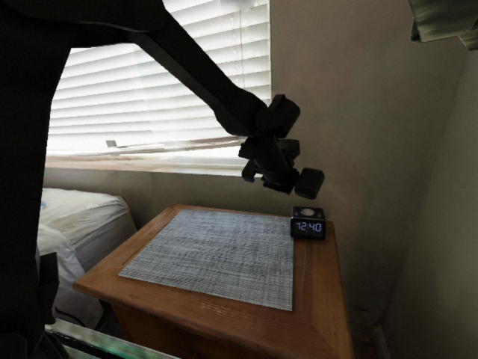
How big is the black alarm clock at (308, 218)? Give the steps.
Actual size ~ 9.7 cm
Opposite edges: (307, 239), (309, 207)
Size in the image = sqrt((309 - 307)**2 + (239 - 207)**2) = 32 px
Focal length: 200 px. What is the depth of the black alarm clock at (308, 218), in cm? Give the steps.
Depth = focal length * actual size / size in the image = 200 * 9.7 / 32 = 60.6 cm
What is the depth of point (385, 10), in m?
0.48
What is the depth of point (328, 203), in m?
0.72
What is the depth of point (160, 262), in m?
0.55
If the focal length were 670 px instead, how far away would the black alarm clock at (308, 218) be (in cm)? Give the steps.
Depth = focal length * actual size / size in the image = 670 * 9.7 / 32 = 203.1 cm
